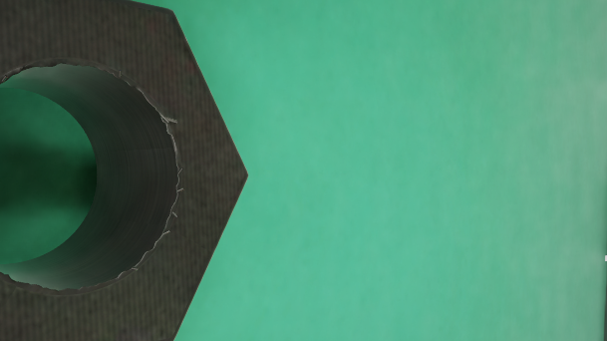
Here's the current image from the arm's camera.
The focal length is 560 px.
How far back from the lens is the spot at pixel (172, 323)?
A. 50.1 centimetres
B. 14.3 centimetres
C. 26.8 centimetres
B
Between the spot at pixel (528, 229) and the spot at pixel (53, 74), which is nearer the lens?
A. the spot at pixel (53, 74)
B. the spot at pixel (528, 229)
A
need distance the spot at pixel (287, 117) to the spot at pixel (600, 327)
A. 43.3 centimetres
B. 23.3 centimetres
A
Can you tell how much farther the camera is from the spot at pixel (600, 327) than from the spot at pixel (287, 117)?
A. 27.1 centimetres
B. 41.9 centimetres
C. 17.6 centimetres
A
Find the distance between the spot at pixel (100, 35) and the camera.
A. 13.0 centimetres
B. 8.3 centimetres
A
